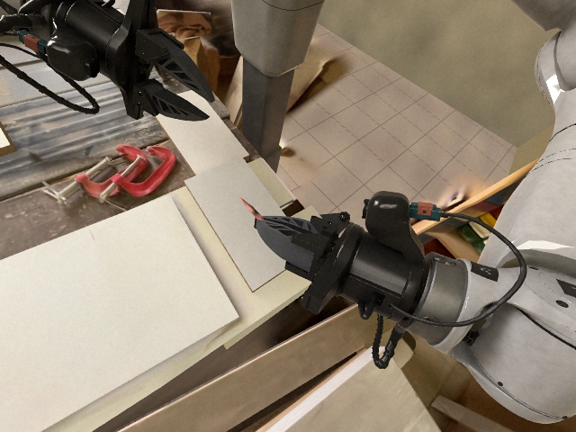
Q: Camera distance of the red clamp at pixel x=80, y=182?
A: Approximately 0.424 m
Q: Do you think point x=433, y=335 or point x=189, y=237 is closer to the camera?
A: Point x=433, y=335
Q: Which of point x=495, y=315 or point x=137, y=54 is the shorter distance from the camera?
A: Point x=495, y=315
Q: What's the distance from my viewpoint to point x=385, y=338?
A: Approximately 0.398 m
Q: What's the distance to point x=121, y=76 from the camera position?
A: Approximately 0.279 m
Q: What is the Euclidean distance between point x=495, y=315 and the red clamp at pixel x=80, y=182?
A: Approximately 0.603 m
